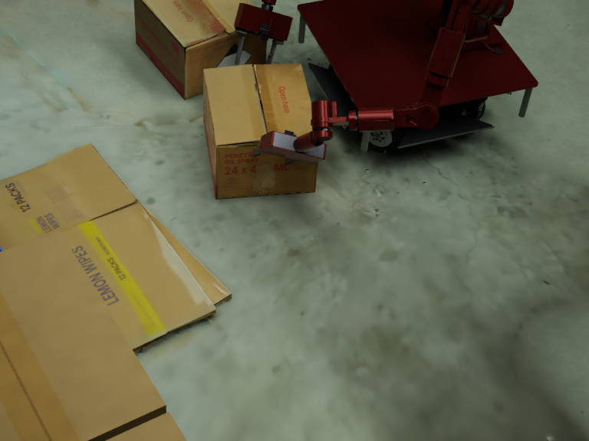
Q1. Of the point at (303,21) and the point at (568,344), which sits deeper in the scene?
A1. The point at (303,21)

Q2. the depth at the point at (220,251) (meters)?
A2. 3.10 m

Q3. The point at (365,246) is how far from the point at (303,21) (meters)?
A3. 0.80 m

Q4. How far into the scene is the point at (365,246), counting from the camera (meters)?
A4. 3.14 m

